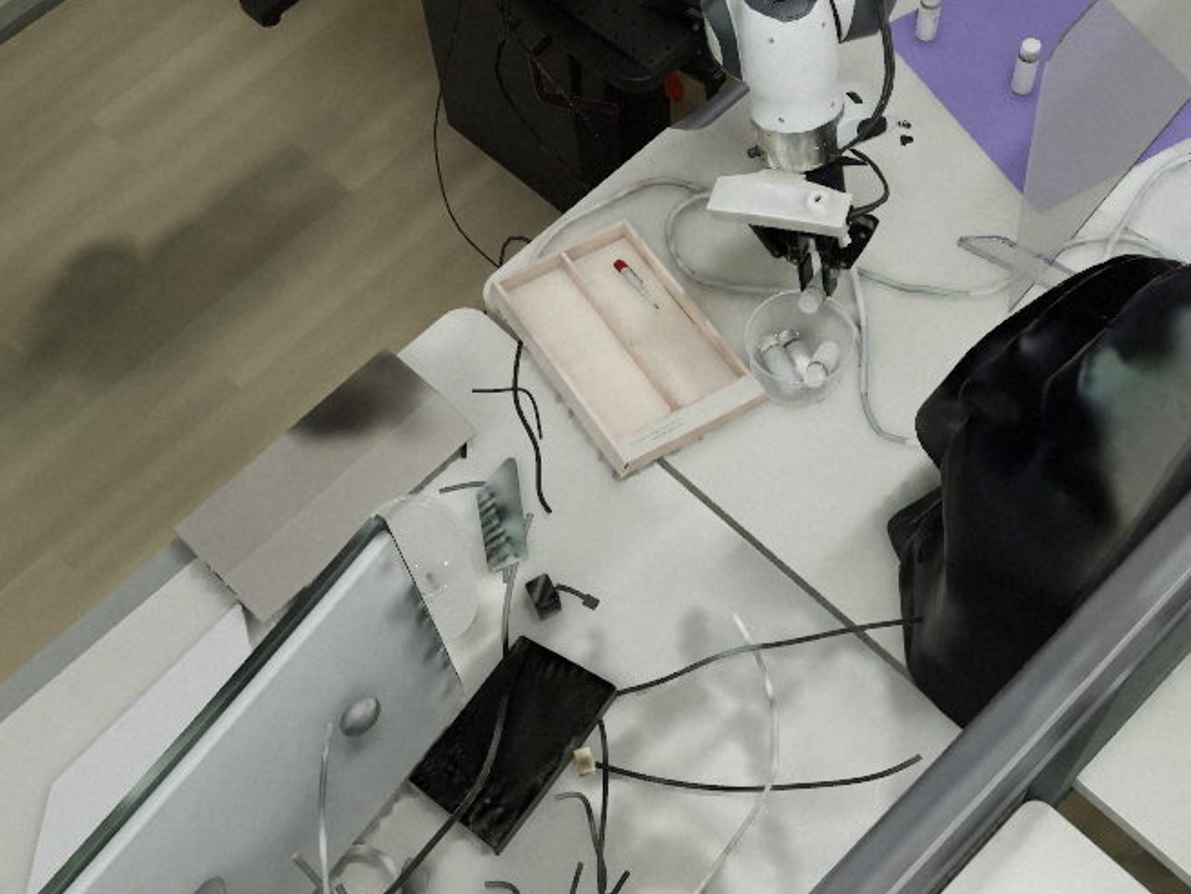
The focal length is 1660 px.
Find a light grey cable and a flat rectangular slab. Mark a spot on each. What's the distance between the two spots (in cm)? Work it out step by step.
Light grey cable: pixel (1135, 204), depth ≈ 186.9 cm
Flat rectangular slab: pixel (253, 531), depth ≈ 173.8 cm
Gap across the image ≈ 103.4 cm
Depth gap = 186.9 - 173.8 = 13.1 cm
Total distance = sqrt(gap across the image^2 + depth gap^2) = sqrt(103.4^2 + 13.1^2) = 104.2 cm
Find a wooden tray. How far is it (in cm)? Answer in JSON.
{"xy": [678, 357], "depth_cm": 184.2}
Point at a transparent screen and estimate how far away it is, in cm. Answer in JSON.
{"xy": [1142, 68], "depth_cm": 174.1}
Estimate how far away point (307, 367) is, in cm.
275.0
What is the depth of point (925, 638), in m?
1.534
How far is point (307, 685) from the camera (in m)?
1.288
